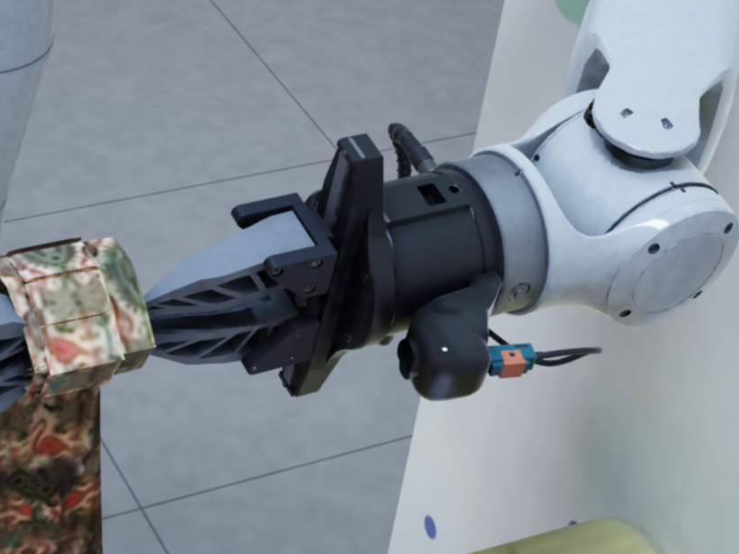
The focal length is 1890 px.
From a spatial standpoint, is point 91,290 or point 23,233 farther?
point 23,233

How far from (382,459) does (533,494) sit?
95.6cm

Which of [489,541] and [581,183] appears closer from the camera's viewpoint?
[581,183]

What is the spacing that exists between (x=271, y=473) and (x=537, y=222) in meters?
1.572

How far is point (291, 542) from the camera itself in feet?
7.539

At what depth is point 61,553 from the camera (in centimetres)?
90.9

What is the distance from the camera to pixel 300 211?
0.819 metres

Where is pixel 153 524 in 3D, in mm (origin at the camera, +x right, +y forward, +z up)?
(-262, 2288, -300)

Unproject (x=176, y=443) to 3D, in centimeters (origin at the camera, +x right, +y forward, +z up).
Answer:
(-24.6, 240.6, -21.2)

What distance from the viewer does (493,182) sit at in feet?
2.800

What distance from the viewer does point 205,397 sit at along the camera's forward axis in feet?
8.148

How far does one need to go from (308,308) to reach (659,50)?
0.734 feet

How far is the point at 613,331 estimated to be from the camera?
1346mm

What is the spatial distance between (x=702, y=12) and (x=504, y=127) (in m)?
0.492

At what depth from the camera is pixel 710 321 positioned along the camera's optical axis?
123.9cm

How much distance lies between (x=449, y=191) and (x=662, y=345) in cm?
48.6

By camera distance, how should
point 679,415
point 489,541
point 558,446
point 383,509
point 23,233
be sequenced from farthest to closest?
point 23,233 → point 383,509 → point 489,541 → point 558,446 → point 679,415

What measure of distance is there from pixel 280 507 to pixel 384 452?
0.178 metres

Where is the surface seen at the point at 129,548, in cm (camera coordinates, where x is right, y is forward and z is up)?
(-28.7, 225.3, -32.3)

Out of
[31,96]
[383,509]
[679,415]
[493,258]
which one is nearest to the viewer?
[493,258]

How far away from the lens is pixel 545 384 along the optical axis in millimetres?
1445

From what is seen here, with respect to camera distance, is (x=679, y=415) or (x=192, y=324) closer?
(x=192, y=324)

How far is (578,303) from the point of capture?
889mm
